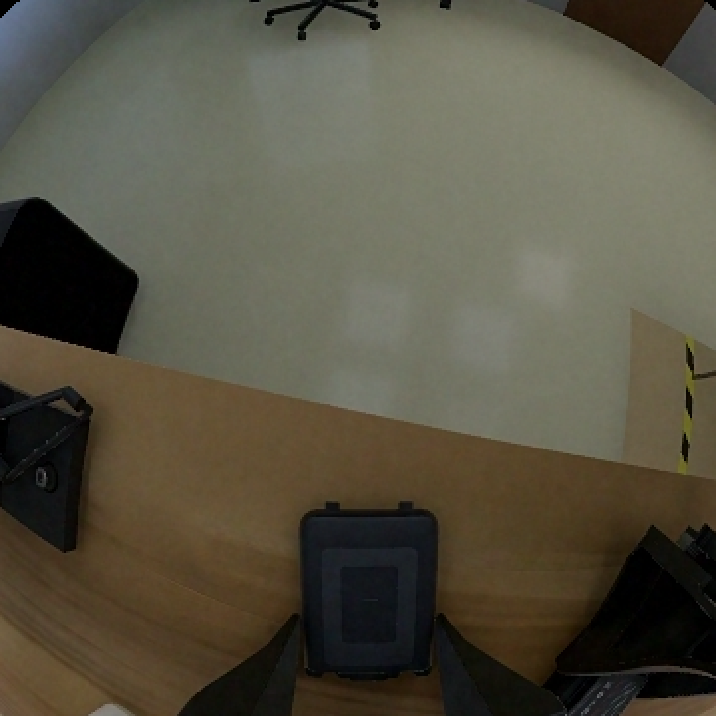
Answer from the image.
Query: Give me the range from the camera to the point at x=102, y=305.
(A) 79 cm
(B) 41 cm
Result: A
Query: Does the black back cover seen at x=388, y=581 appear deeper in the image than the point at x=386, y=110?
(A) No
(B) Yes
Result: A
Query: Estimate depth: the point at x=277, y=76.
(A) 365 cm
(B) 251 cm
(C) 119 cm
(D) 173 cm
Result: C
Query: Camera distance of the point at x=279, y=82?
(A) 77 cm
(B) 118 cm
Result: B
